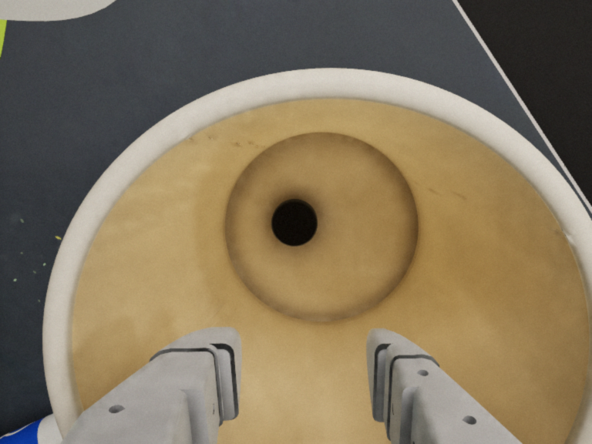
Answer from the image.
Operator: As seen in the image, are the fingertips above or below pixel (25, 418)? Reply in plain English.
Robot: In the image, the fingertips are above pixel (25, 418).
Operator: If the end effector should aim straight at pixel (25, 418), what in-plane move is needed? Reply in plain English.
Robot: 3.3 inches to the left and 3.4 inches down to line up with pixel (25, 418).
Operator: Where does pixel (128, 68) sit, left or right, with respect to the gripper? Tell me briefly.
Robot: Confirmed: left.
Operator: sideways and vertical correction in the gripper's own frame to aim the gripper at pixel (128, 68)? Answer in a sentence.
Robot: Aligning the claw with pixel (128, 68) in the gripper's frame takes 1.7 inches to the left and 0.9 inches up.
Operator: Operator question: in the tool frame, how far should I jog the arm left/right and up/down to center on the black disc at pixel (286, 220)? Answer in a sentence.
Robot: In the tool frame, pointing the fingers straight at the black disc at pixel (286, 220) calls for a shift of 0.1 inches to the right and 0.6 inches down.
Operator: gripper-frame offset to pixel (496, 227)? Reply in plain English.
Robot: 1.7 inches to the right, 0.3 inches up and 1.1 inches forward in the hand's frame.
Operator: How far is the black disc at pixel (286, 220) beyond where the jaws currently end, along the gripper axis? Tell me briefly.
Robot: About 3.2 inches along the axis.
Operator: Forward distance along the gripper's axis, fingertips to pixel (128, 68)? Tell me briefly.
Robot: Something like 4.1 inches.
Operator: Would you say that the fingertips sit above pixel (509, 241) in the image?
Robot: No.
